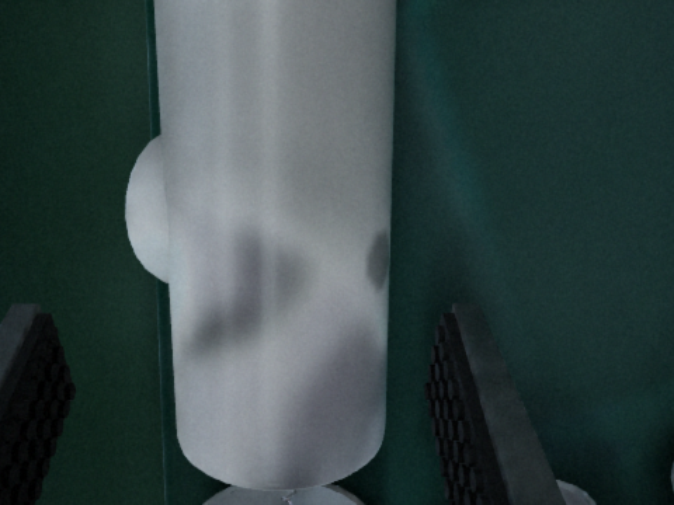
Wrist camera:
1. Looking at this photo, would you say the spot at pixel (379, 10) is nearer to the camera than the spot at pixel (4, 428)?
No
2. how far away is the spot at pixel (391, 107) from the camera in this shot
Answer in centimetres.
About 11.9 centimetres
3. Depth ordering question: the spot at pixel (163, 254) in front of the spot at pixel (13, 375) relative to the camera?
No
4. How far is the tube at (291, 306) from the spot at pixel (330, 450), in centimetres?
About 3.0 centimetres
5. Looking at this photo, what's the depth of the tube at (291, 306), in centimetres?
About 11.1 centimetres
6. what depth is the spot at pixel (330, 450) at
Answer in centimetres.
About 11.9 centimetres
